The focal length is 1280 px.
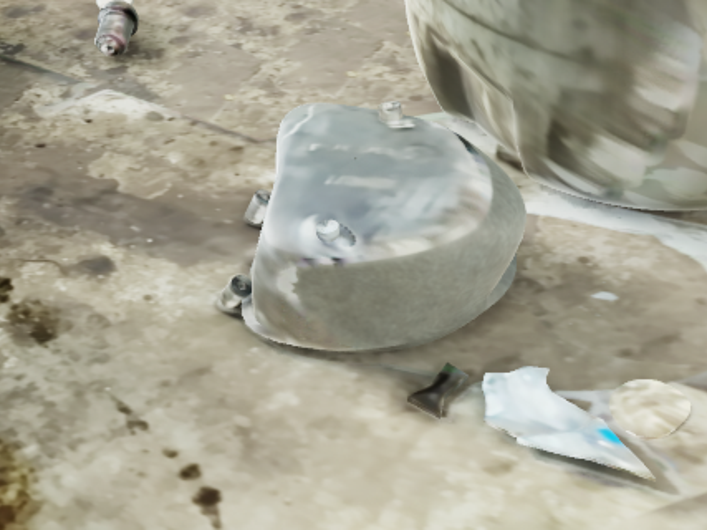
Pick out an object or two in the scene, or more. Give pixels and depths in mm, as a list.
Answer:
- grey valve [111, 38]: 984 mm
- pale blue scrap [529, 419]: 717 mm
- grey metal cover [396, 216]: 728 mm

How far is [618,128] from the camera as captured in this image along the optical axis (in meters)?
0.798

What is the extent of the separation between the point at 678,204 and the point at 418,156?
0.200 m

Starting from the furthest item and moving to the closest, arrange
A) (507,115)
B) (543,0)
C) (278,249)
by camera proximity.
1. (507,115)
2. (543,0)
3. (278,249)

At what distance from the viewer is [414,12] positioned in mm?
887

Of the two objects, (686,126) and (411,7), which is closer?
(686,126)

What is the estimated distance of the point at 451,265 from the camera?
73.0 cm

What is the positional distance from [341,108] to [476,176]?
4.14 inches

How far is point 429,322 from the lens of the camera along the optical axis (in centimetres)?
75.6

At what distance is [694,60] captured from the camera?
75.6 cm

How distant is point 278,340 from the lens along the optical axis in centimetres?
75.5

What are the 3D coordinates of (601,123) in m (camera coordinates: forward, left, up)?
(0.799, -0.156, 0.089)

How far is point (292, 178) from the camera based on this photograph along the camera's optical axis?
0.752 meters

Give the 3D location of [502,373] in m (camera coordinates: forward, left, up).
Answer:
(0.736, -0.086, -0.062)

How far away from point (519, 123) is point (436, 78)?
0.095m

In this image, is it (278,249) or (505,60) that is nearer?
(278,249)

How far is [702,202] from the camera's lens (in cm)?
85.3

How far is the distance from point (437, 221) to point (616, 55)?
0.507 ft
